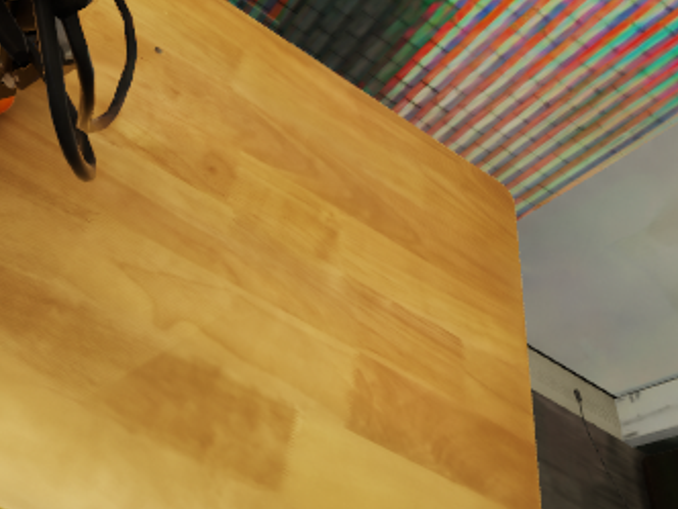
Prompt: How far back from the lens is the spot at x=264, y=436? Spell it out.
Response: Four hundred ninety-five millimetres.

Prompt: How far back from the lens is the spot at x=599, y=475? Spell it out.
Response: One thousand nine hundred sixty-one millimetres.

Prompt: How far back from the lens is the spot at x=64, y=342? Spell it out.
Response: Four hundred twenty-nine millimetres.

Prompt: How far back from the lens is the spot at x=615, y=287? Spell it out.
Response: One thousand seven hundred fifty-eight millimetres.

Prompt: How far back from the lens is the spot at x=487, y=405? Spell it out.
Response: Six hundred seventy millimetres.

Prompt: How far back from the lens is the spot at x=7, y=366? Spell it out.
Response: Three hundred ninety-eight millimetres.

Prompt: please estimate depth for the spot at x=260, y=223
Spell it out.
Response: Five hundred ninety-six millimetres.

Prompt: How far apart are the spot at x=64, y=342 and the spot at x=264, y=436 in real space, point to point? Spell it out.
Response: One hundred seventy millimetres.

